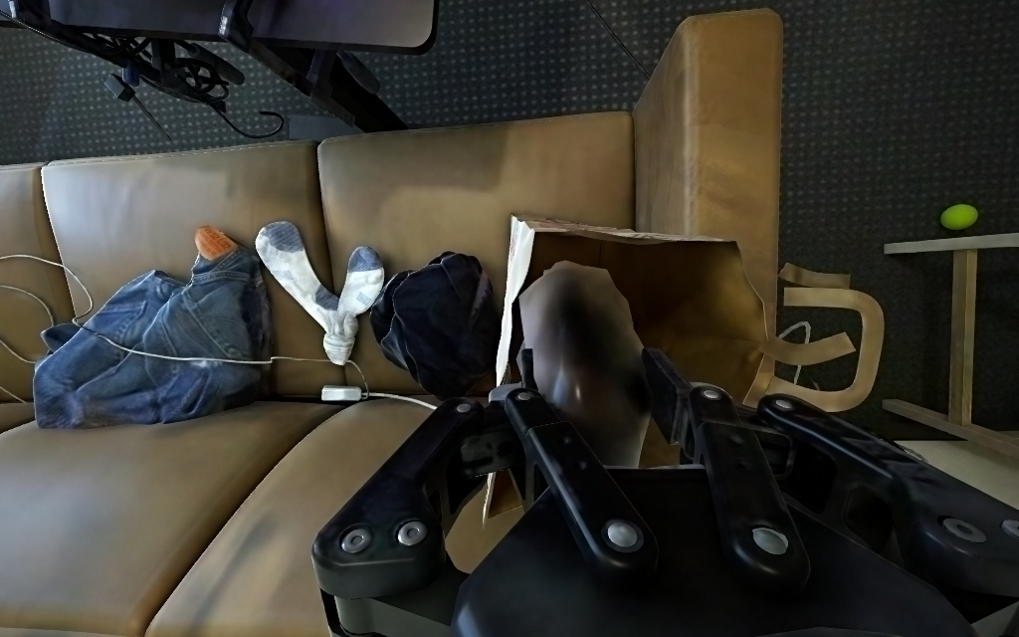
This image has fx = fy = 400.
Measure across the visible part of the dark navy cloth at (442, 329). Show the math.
Real size: about 24.0 cm
Endpoints: (412, 269), (471, 387)
Size in the image = sqrt((471 - 412)^2 + (387 - 269)^2) = 132 px
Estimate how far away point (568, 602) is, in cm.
6.4
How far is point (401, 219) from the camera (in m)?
0.715
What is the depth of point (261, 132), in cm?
116.2
